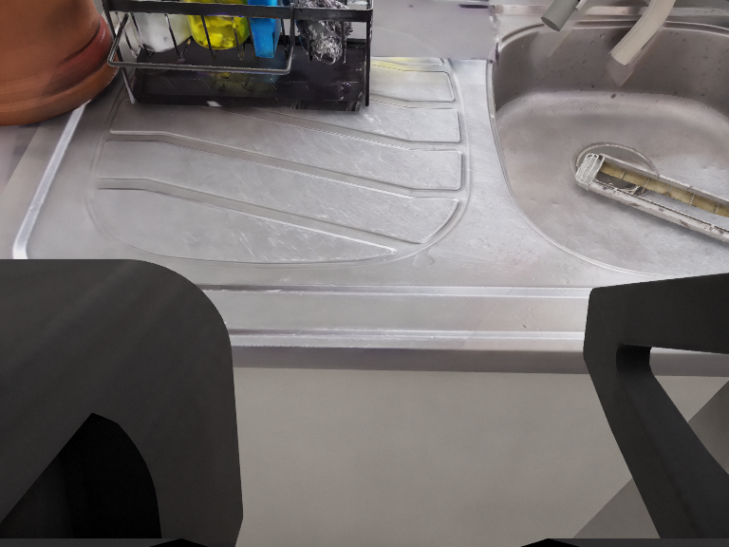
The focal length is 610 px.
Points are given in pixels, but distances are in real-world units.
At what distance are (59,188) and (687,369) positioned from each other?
518 mm

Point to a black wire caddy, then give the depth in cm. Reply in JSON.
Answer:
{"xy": [227, 69], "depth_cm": 51.2}

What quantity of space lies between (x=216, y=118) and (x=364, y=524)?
0.559 metres

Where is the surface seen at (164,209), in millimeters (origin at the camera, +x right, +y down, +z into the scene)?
(-166, -53, 504)

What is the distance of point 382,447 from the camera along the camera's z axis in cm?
61.1

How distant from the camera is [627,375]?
0.334 ft

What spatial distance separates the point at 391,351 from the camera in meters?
0.419

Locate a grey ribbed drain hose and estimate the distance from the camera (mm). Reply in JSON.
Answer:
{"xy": [562, 9], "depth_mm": 618}

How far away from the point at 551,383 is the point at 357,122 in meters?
0.293

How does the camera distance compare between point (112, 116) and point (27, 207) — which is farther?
point (112, 116)

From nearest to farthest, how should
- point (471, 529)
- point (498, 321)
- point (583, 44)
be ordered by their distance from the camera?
point (498, 321) → point (583, 44) → point (471, 529)

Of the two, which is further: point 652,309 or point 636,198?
point 636,198

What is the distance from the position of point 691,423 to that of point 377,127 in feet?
3.339

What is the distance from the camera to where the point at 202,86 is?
604 millimetres

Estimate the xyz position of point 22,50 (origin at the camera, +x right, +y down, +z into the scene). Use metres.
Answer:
(-0.296, -0.193, 0.526)

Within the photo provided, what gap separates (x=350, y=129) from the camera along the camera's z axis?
22.48 inches

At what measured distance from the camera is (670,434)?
0.093 metres

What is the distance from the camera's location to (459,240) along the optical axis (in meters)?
0.484

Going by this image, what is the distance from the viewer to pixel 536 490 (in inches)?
27.50
